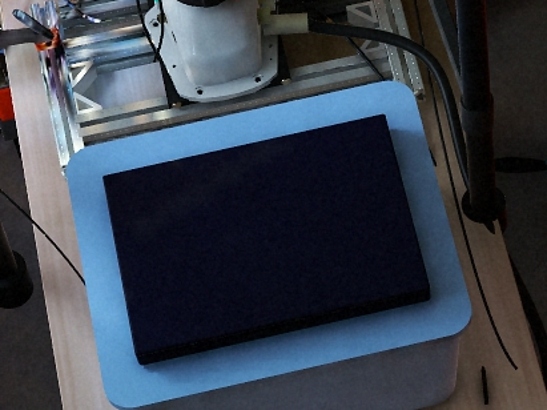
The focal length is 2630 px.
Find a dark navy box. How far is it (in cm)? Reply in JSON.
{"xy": [186, 241], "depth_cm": 319.5}
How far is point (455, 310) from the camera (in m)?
3.158
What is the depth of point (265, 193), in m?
3.227
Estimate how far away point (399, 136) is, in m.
3.302
